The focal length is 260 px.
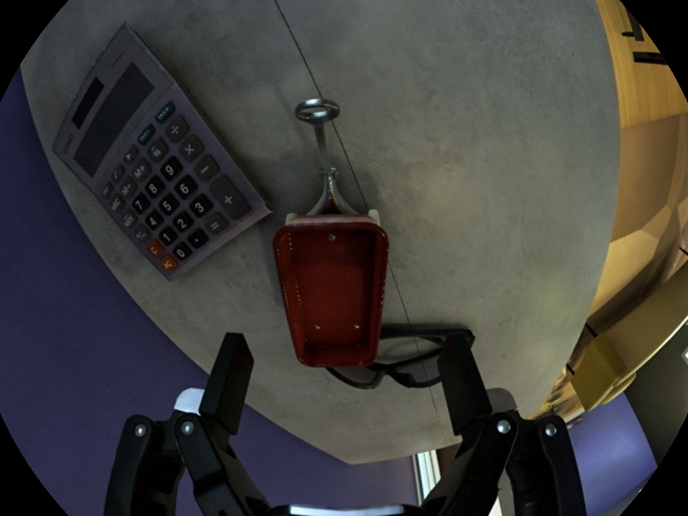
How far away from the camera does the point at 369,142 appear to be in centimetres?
12.5

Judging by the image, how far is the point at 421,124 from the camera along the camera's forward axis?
0.119 metres

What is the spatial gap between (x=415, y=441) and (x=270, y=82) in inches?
20.88

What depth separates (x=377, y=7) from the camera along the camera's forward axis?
0.084m

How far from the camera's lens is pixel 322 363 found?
0.158 m

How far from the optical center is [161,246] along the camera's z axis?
141 millimetres

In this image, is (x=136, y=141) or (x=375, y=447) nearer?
(x=136, y=141)

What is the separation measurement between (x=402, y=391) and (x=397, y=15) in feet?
1.057

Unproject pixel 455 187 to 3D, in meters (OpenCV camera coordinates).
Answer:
(0.065, -0.041, 0.138)

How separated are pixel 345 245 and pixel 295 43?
10.7 cm

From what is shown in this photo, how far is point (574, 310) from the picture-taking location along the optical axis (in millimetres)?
205

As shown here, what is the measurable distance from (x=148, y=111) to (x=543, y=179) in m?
0.239

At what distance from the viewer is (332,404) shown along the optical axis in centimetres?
27.4

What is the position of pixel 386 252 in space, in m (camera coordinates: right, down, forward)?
(0.018, -0.002, 0.111)

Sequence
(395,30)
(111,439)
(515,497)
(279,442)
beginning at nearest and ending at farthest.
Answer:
(515,497) < (395,30) < (111,439) < (279,442)

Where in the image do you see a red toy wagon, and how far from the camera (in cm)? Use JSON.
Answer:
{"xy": [326, 316], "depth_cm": 15.3}

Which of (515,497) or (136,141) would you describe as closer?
(515,497)

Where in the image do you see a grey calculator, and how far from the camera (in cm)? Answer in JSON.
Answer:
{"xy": [209, 201], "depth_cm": 12.7}

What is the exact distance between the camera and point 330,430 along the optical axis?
12.89 inches
